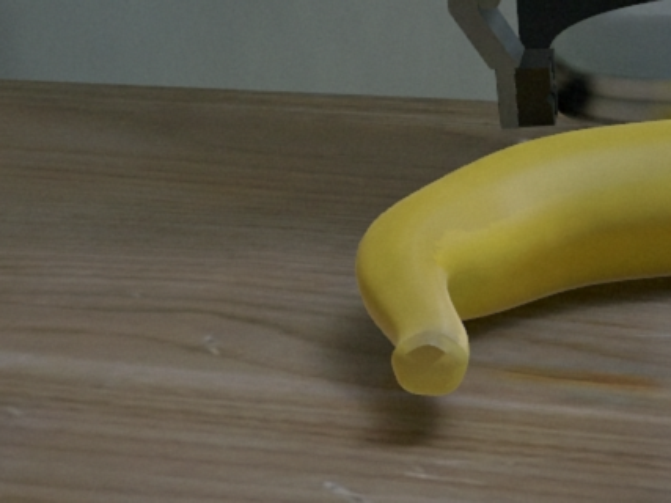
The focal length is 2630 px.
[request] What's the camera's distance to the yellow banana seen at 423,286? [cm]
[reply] Looks like 58.8 centimetres.
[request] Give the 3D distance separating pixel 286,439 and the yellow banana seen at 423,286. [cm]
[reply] Close to 4.6 centimetres.
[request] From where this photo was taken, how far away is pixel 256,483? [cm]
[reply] Roughly 55.6 centimetres.
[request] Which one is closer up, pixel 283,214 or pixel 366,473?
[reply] Pixel 366,473 sits closer.
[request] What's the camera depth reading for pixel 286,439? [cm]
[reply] Depth: 57.6 centimetres.
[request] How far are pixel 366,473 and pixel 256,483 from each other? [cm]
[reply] Roughly 2.3 centimetres in a straight line.
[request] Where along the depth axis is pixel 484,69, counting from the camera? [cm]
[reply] Its depth is about 203.0 centimetres.
